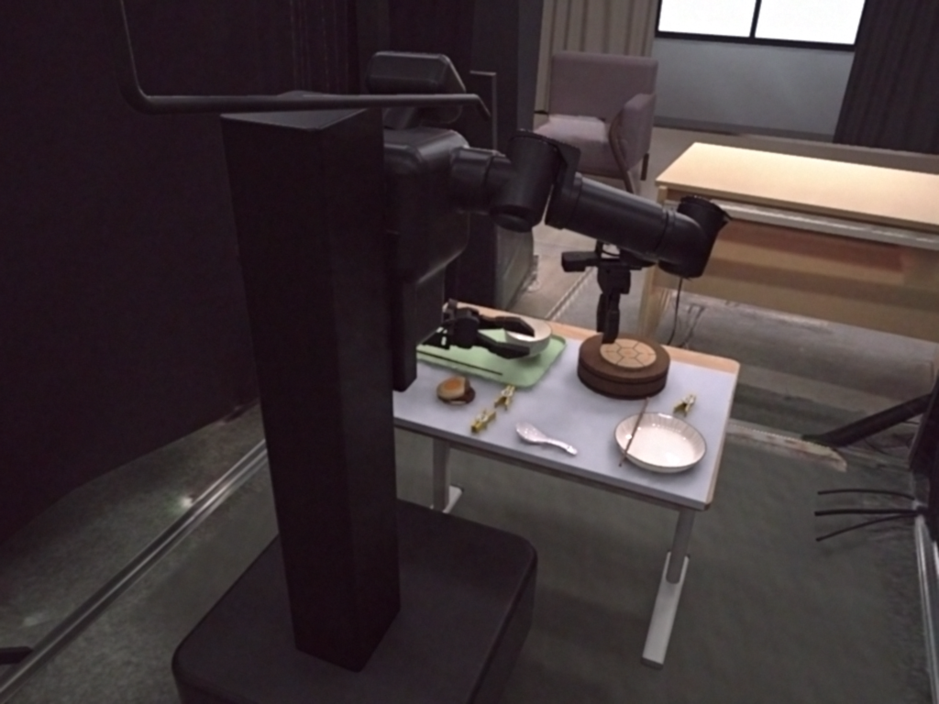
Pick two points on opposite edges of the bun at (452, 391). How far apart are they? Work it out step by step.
Physical span ≈ 8.8 cm
Edge pixels: (436, 391), (474, 391)
Span in the image = 474 - 436 = 38 px
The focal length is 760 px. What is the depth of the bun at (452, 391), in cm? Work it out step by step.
Distance from the camera = focal length · physical span / span in the image = 760 · 8.8 / 38 = 176.0 cm
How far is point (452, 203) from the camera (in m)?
1.205
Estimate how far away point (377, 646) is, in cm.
148.3
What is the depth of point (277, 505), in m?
1.284
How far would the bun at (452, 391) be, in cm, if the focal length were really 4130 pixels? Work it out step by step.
Distance from the camera = focal length · physical span / span in the image = 4130 · 8.8 / 38 = 956.4 cm
